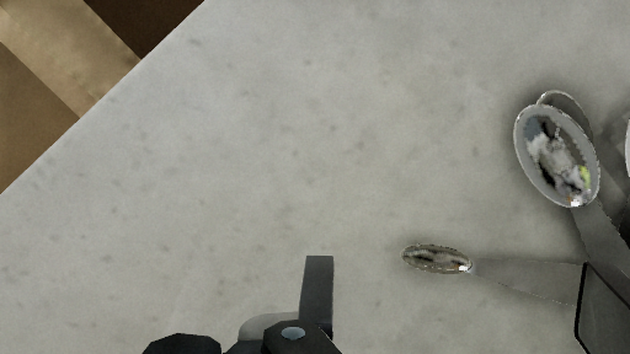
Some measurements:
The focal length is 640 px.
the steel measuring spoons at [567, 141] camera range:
238 mm.
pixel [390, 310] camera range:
266 mm.
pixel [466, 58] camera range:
234 mm.
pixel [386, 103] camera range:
239 mm.
